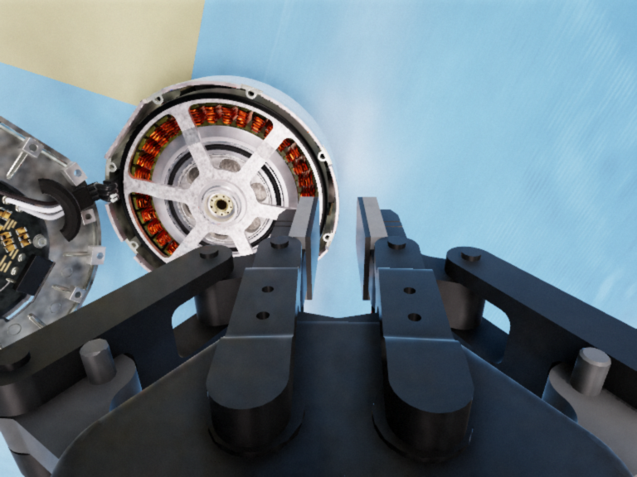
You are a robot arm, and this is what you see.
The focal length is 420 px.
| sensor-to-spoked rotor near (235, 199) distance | 169 millimetres |
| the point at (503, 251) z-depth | 215 millimetres |
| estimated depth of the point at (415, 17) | 171 millimetres |
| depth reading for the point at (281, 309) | 81 millimetres |
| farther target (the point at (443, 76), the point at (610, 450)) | the point at (443, 76) |
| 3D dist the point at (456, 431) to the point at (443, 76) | 159 millimetres |
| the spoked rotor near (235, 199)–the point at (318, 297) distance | 86 millimetres |
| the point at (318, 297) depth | 232 millimetres |
